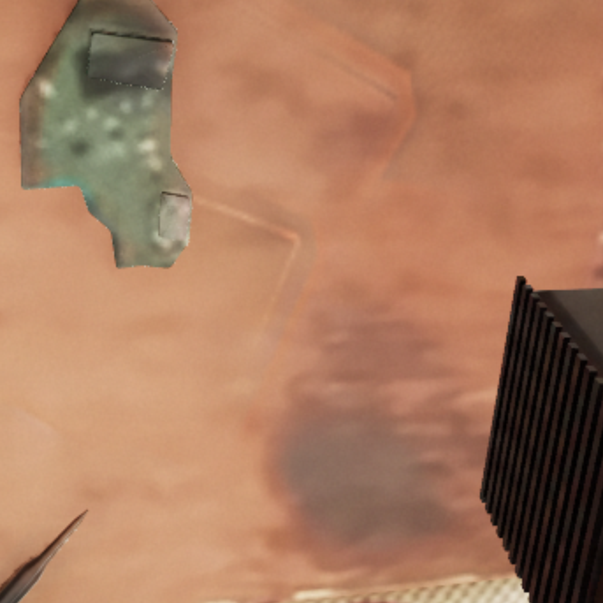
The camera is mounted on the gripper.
Camera distance of the small green circuit board at (79,132)? Answer in millimetres. Number only. Answer: 161
Estimate, in the real 3D scene, the distance from the surface at (271,375) to the small green circuit board at (79,132). Answer in millimetres. Number only. Answer: 50
the surface at (586,391) or the surface at (108,340) nearer to camera Answer: surface at (586,391)
From where this photo was taken, how far away is the surface at (378,234)? Answer in millimetres. Number only. Answer: 174
Camera distance of the surface at (58,276)? Answer in millimetres. Number only. Answer: 170
Give me the range from the camera to the surface at (331,118). Answer in millimetres. Number only. Answer: 167
